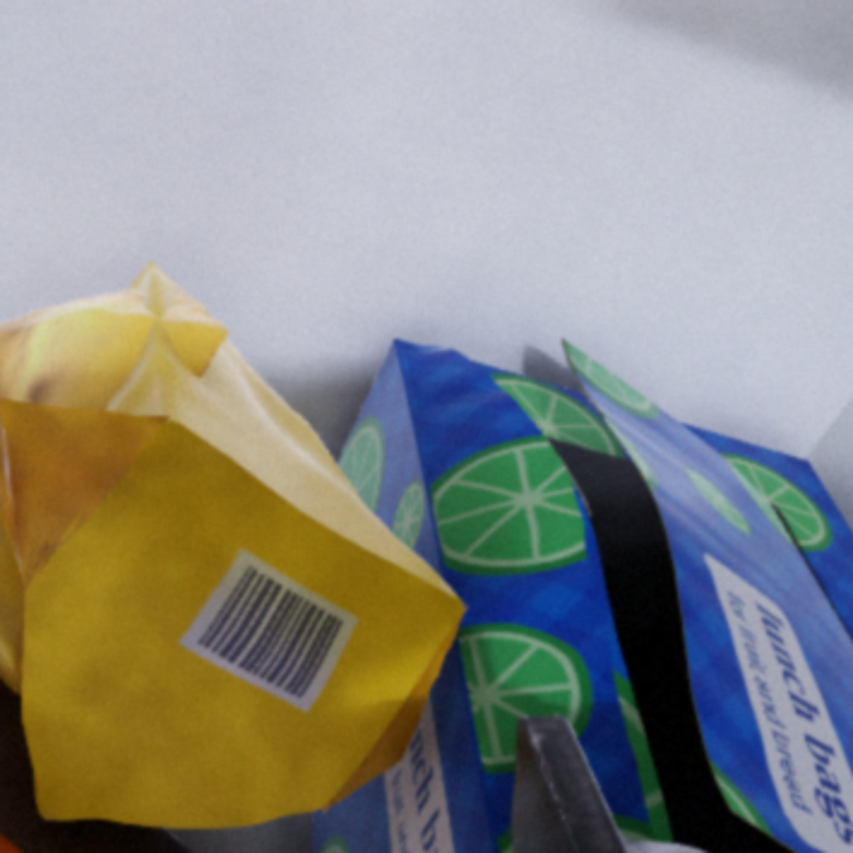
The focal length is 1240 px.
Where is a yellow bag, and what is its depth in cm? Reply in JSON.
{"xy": [90, 493], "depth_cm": 20.6}
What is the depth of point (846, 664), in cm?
25.7
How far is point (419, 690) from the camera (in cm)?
23.2
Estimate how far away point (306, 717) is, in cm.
22.0
